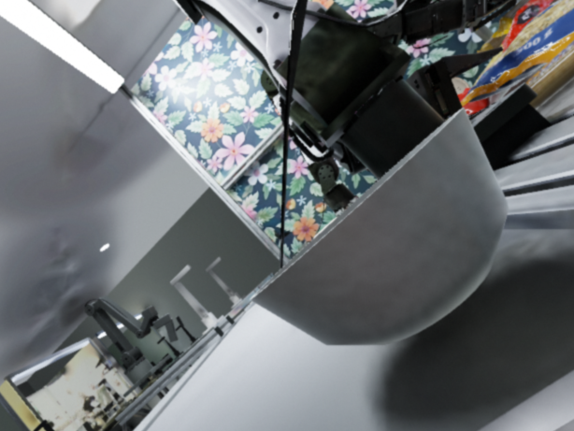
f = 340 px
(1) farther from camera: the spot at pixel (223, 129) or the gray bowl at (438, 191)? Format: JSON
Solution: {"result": "spot at pixel (223, 129)"}
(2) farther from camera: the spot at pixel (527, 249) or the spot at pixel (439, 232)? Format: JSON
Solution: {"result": "spot at pixel (527, 249)"}
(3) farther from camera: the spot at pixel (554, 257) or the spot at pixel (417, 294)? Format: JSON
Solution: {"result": "spot at pixel (554, 257)"}
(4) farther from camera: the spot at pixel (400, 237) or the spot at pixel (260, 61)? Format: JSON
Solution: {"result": "spot at pixel (260, 61)"}
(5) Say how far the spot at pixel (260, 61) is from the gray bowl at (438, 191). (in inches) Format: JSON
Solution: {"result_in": 16.9}
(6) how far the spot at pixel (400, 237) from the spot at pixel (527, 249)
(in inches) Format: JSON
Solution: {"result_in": 2.7}
